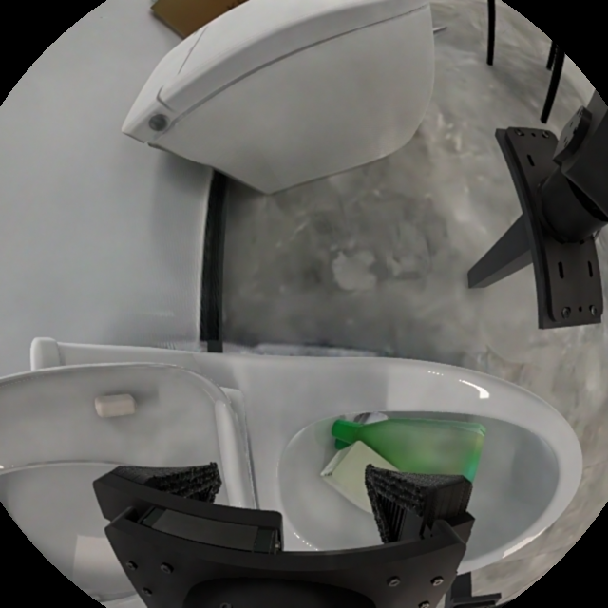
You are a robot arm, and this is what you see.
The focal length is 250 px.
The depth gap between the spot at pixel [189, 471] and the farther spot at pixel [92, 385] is 6.6 centimeters.
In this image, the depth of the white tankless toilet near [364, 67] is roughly 28.9 centimeters.
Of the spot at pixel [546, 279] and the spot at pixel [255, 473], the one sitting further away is the spot at pixel [255, 473].
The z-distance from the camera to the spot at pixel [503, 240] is 26.5 centimeters.
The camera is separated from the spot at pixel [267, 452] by 27.2 centimeters.
